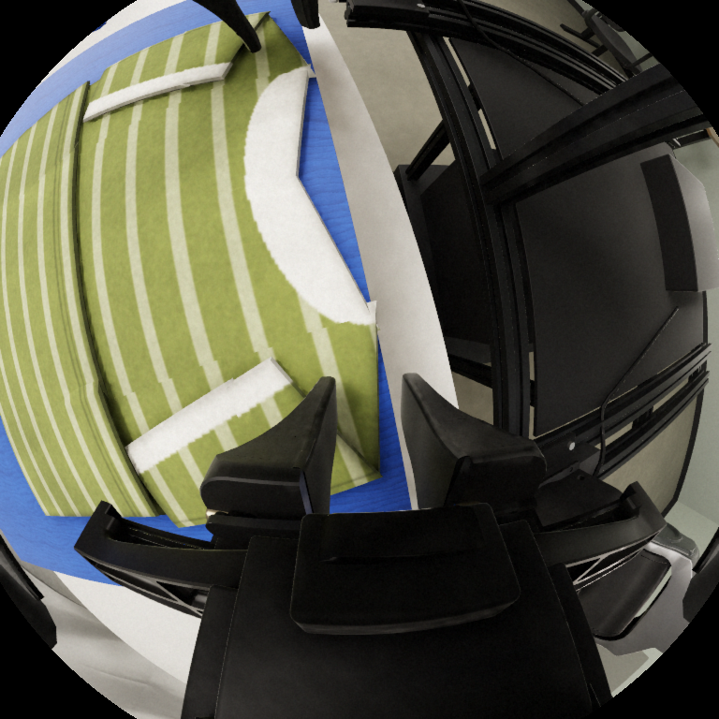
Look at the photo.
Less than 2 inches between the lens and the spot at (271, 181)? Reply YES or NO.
NO.
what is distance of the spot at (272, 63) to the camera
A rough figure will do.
About 4 inches.
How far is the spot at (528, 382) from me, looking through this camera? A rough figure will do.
About 10 inches.
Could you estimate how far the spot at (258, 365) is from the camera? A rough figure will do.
About 5 inches.
